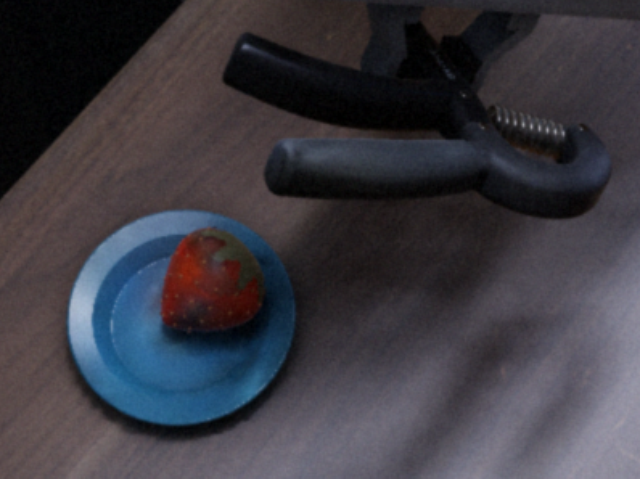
Prompt: Which sits further from the lens, the red strawberry or the hand grip exerciser?
Options: the hand grip exerciser | the red strawberry
Response: the red strawberry

Prompt: Does the red strawberry measure less than 0.02 meters from side to side?
Options: Yes | No
Response: No

